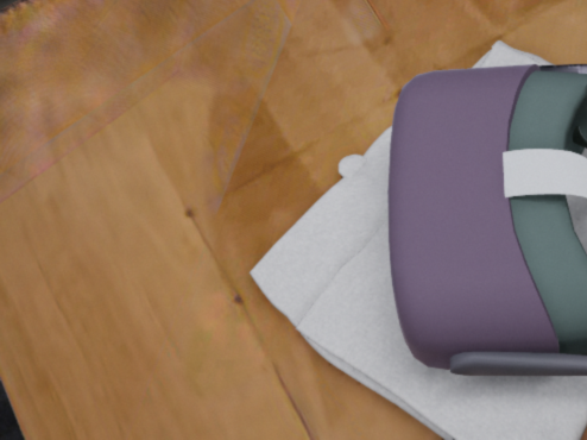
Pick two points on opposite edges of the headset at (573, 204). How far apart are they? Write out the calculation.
Actual size: about 16.8 cm
Opposite edges: (573, 64), (573, 375)
Size in the image = 375 - 64 = 311 px
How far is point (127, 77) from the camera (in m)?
0.74
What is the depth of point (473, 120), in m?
0.57
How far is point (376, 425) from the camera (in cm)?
59.9
